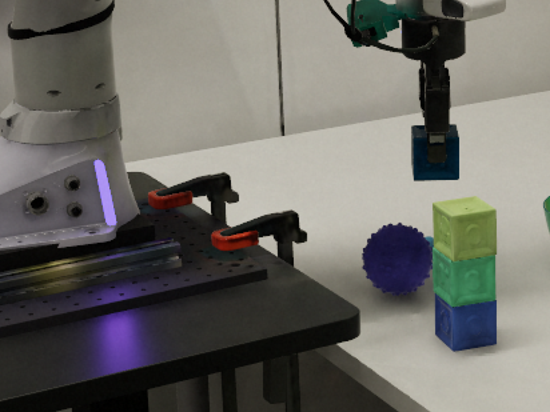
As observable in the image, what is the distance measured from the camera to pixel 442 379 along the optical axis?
7.094ft

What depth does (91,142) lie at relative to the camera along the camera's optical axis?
2.17 m

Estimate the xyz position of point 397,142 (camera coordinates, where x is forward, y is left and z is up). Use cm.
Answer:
(301.8, -18.4, 9.6)

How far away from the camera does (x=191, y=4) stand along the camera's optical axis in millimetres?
2951

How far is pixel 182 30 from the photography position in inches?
116.38

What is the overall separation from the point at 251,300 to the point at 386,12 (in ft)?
1.32

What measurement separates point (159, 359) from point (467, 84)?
1.33 meters

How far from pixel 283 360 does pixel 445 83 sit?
14.77 inches

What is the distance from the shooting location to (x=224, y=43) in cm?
299.2

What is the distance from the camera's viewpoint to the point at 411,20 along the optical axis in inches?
91.14

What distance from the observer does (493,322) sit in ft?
7.34

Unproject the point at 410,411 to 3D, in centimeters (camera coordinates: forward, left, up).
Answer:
(212.7, -14.3, -21.7)

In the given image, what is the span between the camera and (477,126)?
10.112 ft
